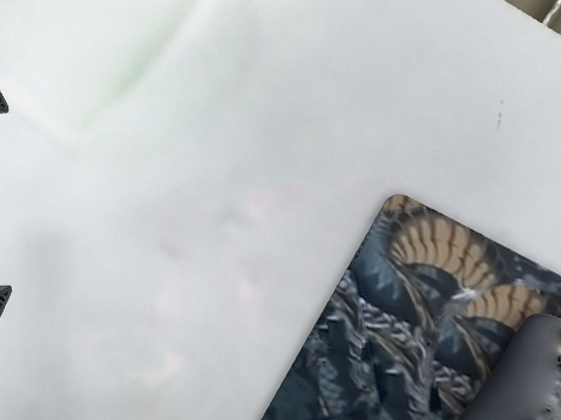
Of the spot at pixel (405, 275) and the spot at pixel (206, 36), the more distant from the viewpoint is the spot at pixel (405, 275).
Looking through the camera, the spot at pixel (352, 112) is about 28.5 cm away.
As far as I can tell, the spot at pixel (310, 280) is 28.5 cm from the camera.
The range from the camera to the spot at pixel (246, 373) is 27.8 cm.
The estimated distance from the spot at pixel (352, 112) to the spot at pixel (246, 373) is 17.9 cm.
Relative to the camera, the spot at pixel (303, 333) sits at a depth of 28.6 cm.
The spot at pixel (113, 323) lies at roughly 25.1 cm from the camera.
